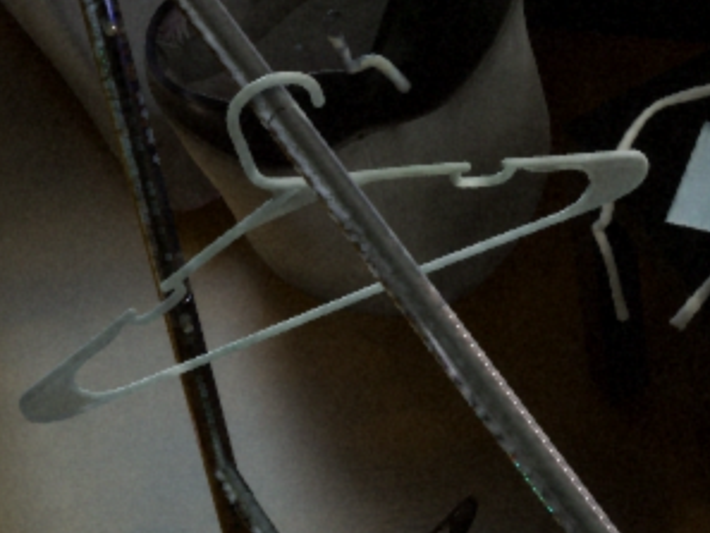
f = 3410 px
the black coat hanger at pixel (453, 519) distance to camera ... 2.9m
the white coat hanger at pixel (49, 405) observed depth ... 2.1m
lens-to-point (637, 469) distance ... 3.7m
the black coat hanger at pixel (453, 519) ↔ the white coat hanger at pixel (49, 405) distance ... 0.8m
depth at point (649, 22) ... 4.0m
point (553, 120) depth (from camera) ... 4.0m
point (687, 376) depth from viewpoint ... 3.7m
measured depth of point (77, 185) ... 4.0m
